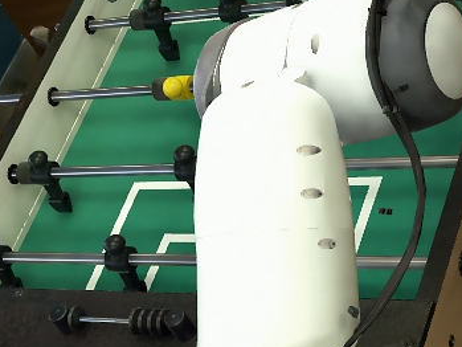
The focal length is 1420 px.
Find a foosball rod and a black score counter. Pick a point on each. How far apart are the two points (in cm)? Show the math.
Foosball rod: at (119, 252), depth ~ 179.6 cm
Black score counter: at (183, 326), depth ~ 159.8 cm
Gap across the image ~ 10.8 cm
Depth gap = 179.6 - 159.8 = 19.8 cm
Distance = sqrt(gap across the image**2 + depth gap**2) = sqrt(10.8**2 + 19.8**2) = 22.6 cm
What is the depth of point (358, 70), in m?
0.983
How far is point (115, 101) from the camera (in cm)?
216.1
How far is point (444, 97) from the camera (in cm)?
97.9
